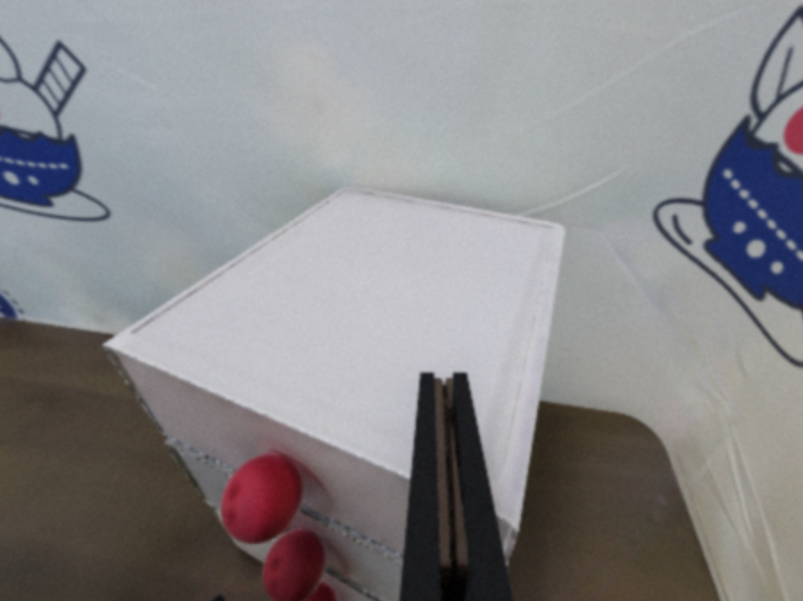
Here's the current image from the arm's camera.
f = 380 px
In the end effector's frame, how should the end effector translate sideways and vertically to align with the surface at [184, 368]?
103 mm to the left / 20 mm down
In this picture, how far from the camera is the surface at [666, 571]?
roughly 280 mm
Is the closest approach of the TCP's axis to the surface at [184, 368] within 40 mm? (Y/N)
N
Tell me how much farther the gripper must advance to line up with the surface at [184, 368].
roughly 34 mm
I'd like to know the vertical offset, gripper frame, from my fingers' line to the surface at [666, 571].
247 mm down
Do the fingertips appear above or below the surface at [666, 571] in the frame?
above
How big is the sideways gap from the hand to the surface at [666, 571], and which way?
175 mm to the right
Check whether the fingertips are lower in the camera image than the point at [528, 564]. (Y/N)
N
